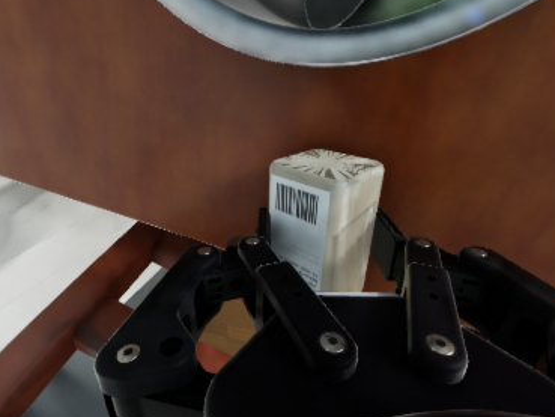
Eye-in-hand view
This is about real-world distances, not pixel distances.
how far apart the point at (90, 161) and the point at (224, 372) Around 214 millimeters.
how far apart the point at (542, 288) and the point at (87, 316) Around 281 millimeters.
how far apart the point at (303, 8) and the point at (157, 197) Around 155 millimeters.
